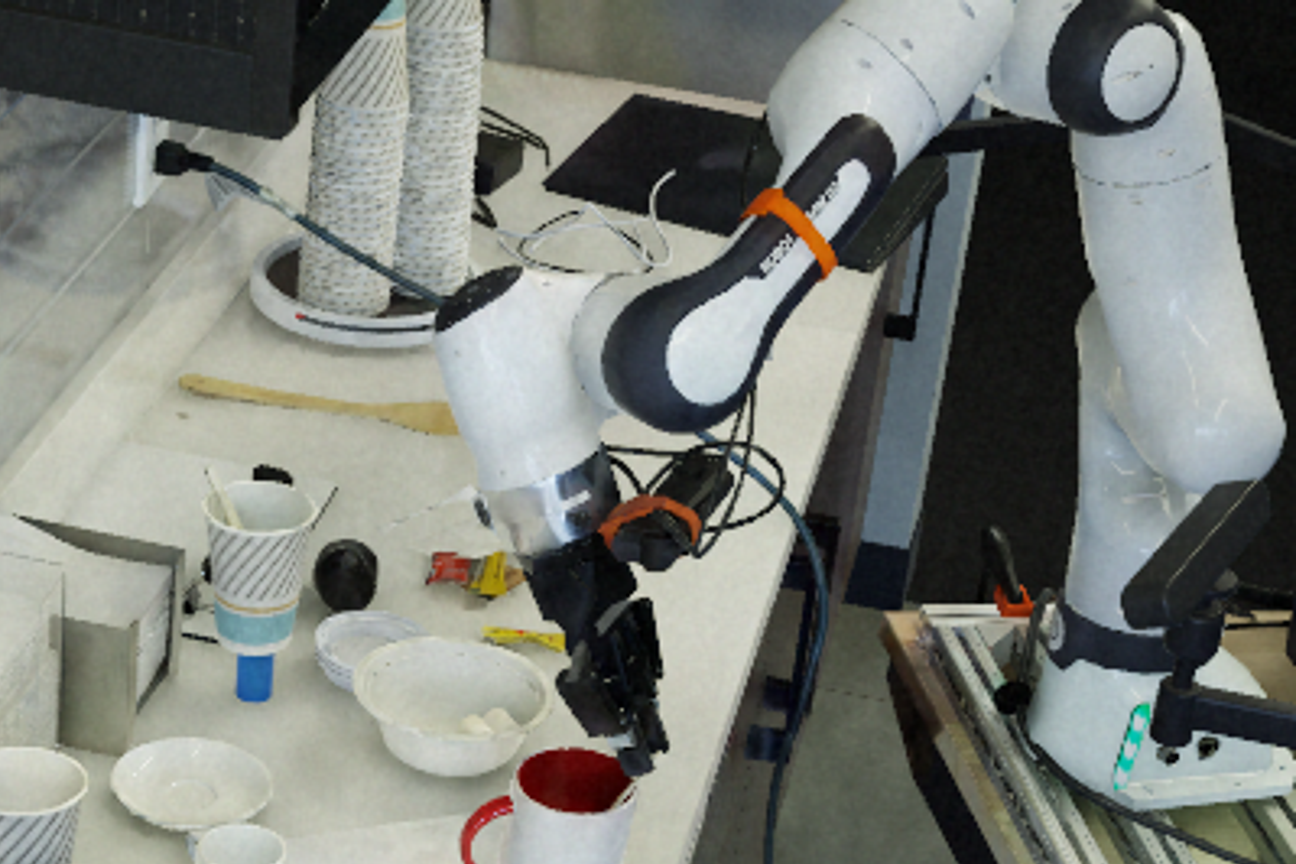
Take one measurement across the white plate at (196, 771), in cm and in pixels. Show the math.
Physical size ≈ 11.9 cm
Edges: (111, 784), (272, 784)
Size in the image = 272 - 111 = 161 px
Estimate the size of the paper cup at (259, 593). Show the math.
Physical size ≈ 13.5 cm
Edges: (259, 480), (259, 655)
Size in the image = 655 - 480 = 175 px
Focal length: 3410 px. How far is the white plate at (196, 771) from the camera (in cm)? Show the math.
Distance = focal length · physical size / size in the image = 3410 · 11.9 / 161 = 252.0 cm
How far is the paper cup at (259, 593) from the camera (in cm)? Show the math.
Distance = focal length · physical size / size in the image = 3410 · 13.5 / 175 = 263.1 cm
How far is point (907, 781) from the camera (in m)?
4.289
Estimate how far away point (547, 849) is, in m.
2.367
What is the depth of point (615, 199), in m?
3.610
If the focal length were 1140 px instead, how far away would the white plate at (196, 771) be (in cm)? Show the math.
Distance = focal length · physical size / size in the image = 1140 · 11.9 / 161 = 84.3 cm
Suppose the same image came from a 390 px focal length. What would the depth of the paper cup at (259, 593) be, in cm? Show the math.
Distance = focal length · physical size / size in the image = 390 · 13.5 / 175 = 30.1 cm
